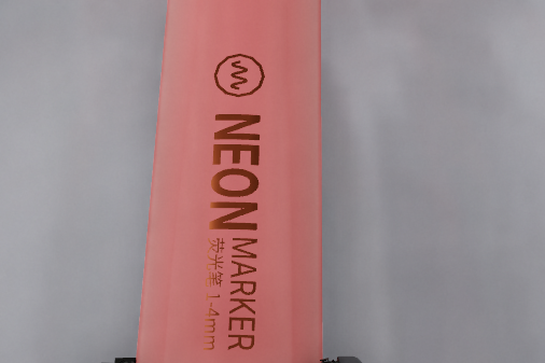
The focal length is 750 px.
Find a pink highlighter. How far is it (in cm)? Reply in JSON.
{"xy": [256, 254], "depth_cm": 9.7}
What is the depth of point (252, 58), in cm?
10.8
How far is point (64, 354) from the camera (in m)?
0.130
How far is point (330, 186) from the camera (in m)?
0.142
